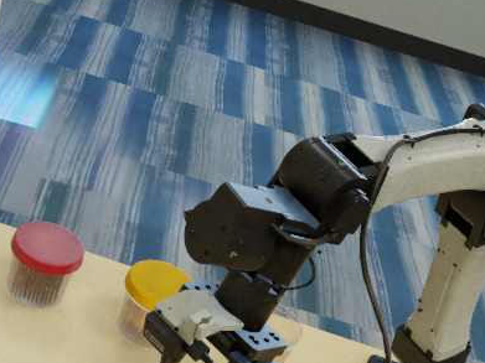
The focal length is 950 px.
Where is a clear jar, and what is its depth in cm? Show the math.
Location: (47, 296)
Opposite edges: (6, 273), (64, 295)
Size in the image = √((64 - 6)² + (295 - 273)²) = 62 px
True size ≈ 7.8 cm
Distance = focal length × true size / size in the image = 950 × 7.8 / 62 = 119.5 cm
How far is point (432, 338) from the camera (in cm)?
112.5
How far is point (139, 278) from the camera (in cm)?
118.6
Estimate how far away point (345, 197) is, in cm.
82.1
